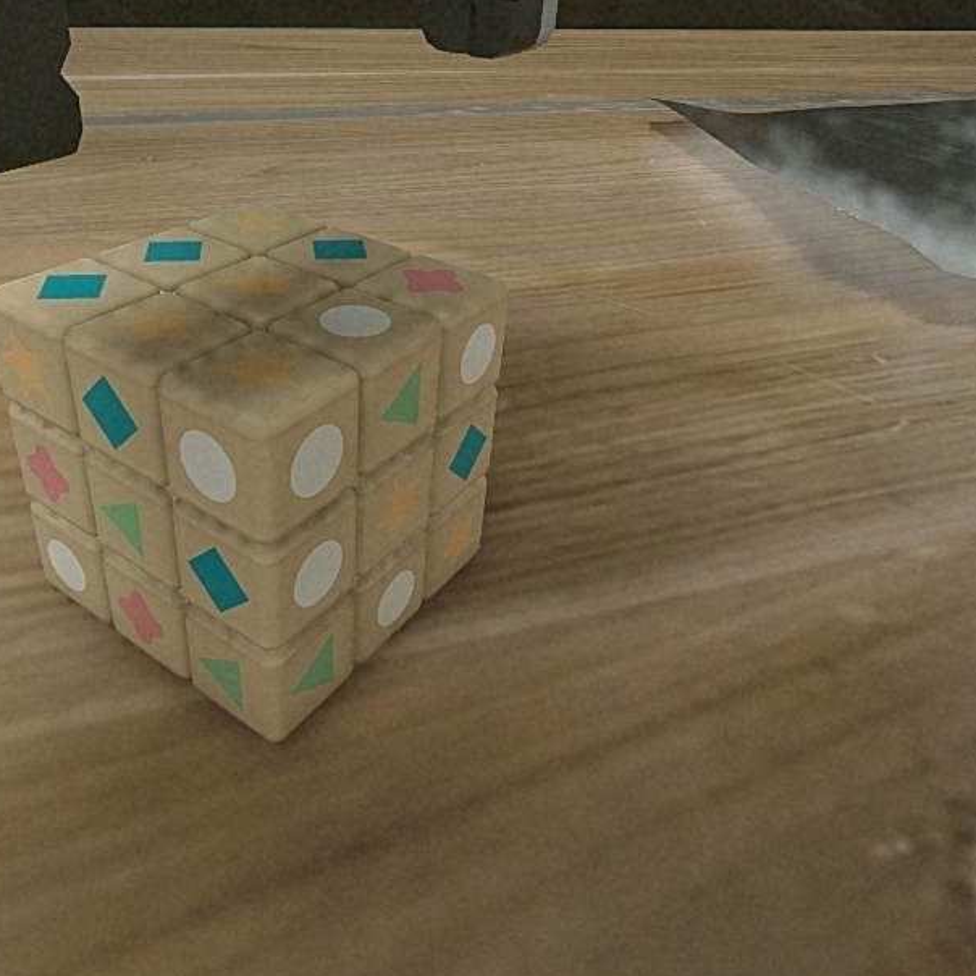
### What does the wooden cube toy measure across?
About 7.7 centimetres, judging by the image.

